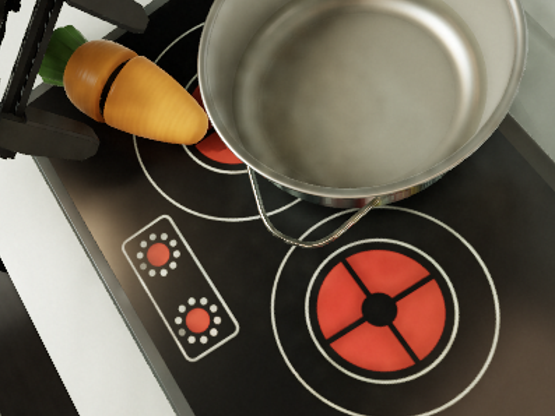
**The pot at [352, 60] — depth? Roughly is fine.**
approx. 32 centimetres

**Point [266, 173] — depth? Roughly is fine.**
approx. 26 centimetres

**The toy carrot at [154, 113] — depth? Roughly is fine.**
approx. 30 centimetres

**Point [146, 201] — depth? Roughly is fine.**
approx. 32 centimetres

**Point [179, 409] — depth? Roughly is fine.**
approx. 29 centimetres

